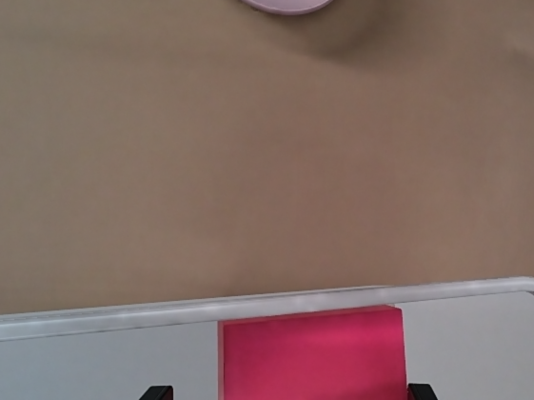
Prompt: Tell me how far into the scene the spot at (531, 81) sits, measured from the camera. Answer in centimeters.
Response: 26.2

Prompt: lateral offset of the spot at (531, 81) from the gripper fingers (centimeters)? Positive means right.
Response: +14.1

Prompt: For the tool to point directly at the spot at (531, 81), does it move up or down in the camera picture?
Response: up

